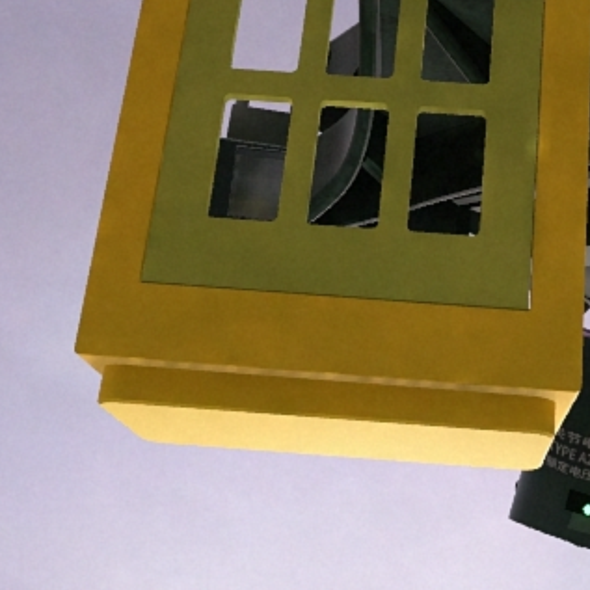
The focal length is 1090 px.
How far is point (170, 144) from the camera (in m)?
0.146
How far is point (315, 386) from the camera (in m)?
0.138
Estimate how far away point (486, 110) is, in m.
0.146
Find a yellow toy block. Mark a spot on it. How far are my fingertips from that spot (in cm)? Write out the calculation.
Where the fingertips would meet: pixel (356, 497), depth ≈ 13.7 cm
Yellow toy block: pixel (440, 378), depth ≈ 13.4 cm
Forward = object depth - fingertip depth = 13.4 - 13.7 = -0.3 cm
Right of the fingertips ≈ 1.0 cm
Down from the fingertips ≈ -1.5 cm
Total distance = √(forward² + right² + down²) = √((-0.3)² + 1.0² + (-1.5)²) = 1.8 cm
